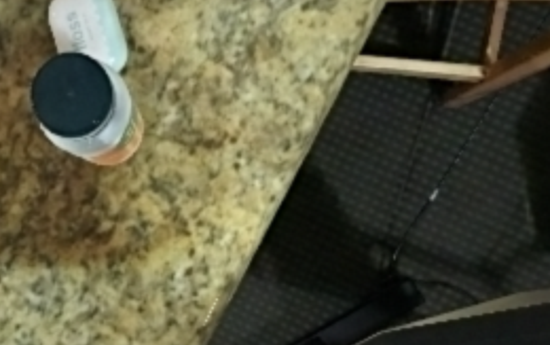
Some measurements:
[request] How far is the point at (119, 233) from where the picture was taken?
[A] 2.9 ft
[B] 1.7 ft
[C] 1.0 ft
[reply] C
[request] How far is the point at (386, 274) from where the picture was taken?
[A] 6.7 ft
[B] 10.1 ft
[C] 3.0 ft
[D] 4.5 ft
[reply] D
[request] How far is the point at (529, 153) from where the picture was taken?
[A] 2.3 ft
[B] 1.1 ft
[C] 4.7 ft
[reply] C
